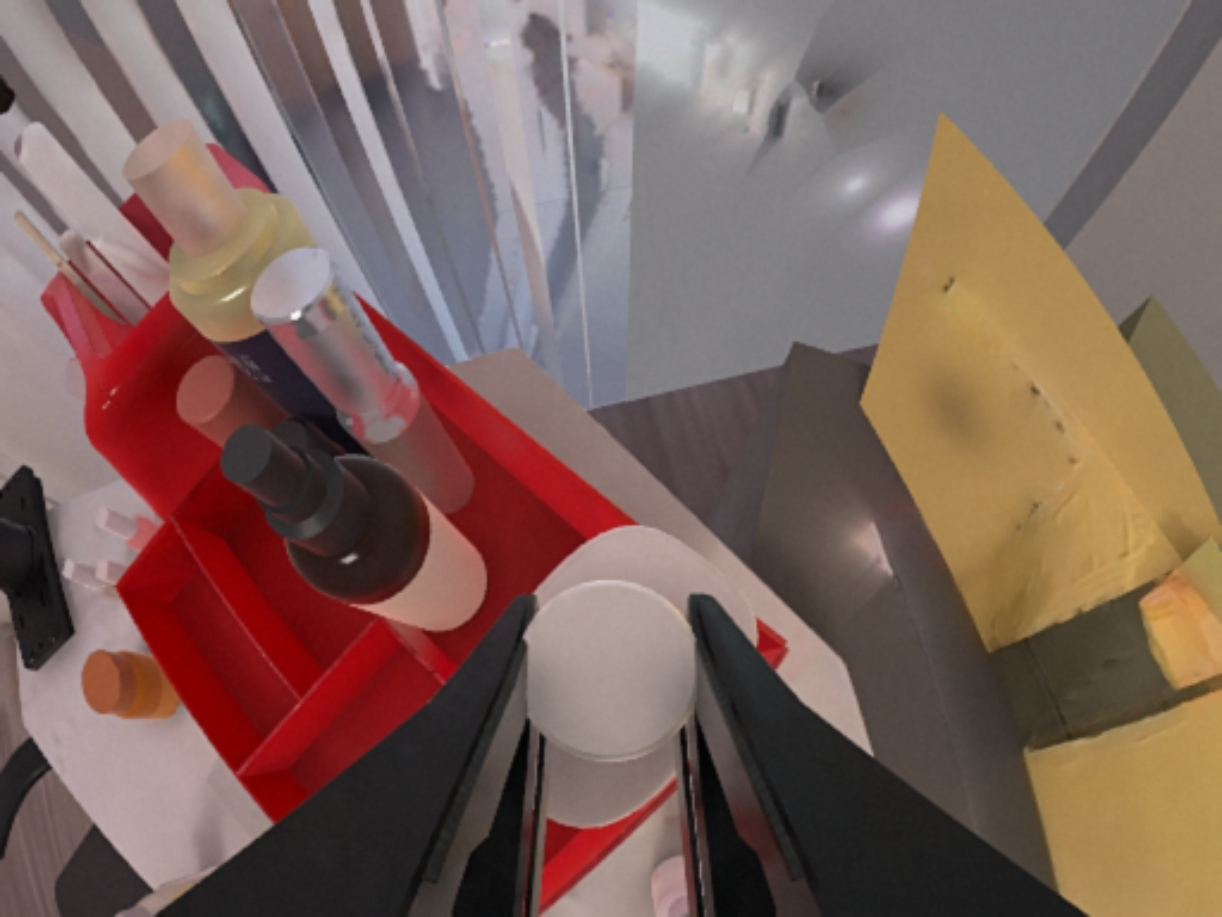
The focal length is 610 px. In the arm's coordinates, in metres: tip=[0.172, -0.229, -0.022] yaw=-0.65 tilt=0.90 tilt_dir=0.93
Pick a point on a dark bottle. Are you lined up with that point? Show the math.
Dark bottle: pixel (378, 576)
Spot straight below the gripper: (610, 634)
Error right in the image ≈ -0.061 m
Error up in the image ≈ 0.016 m
Image right, in the arm's axes = (cos(yaw), sin(yaw)) = (cos(-0.65), sin(-0.65)) = (0.796, -0.605)
Image up, in the arm's axes = (-sin(yaw), cos(yaw)) = (0.605, 0.796)
Move = error right × image right + error up × image up = -0.061 × (0.796, -0.605) + 0.016 × (0.605, 0.796) = (-0.039, 0.050) m
Target = tip + move = (0.172, -0.229) + (-0.039, 0.050) = (0.133, -0.179) m
Distance to move = √((-0.039)² + 0.050²) = 0.063 m
Lined up (within 0.02 m)? 0.063 ≥ 0.02, so no
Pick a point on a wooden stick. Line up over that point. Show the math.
Wooden stick: pixel (25, 225)
Spot straight below the gripper: (610, 634)
Error right in the image ≈ -0.272 m
Error up in the image ≈ 0.158 m
Image right, in the arm's axes = (cos(yaw), sin(yaw)) = (cos(-0.65), sin(-0.65)) = (0.796, -0.605)
Image up, in the arm's axes = (-sin(yaw), cos(yaw)) = (0.605, 0.796)
Move = error right × image right + error up × image up = -0.272 × (0.796, -0.605) + 0.158 × (0.605, 0.796) = (-0.121, 0.290) m
Target = tip + move = (0.172, -0.229) + (-0.121, 0.290) = (0.051, 0.061) m
Distance to move = √((-0.121)² + 0.290²) = 0.314 m
Lined up already (within 0.02 m)? 0.314 ≥ 0.02, so no
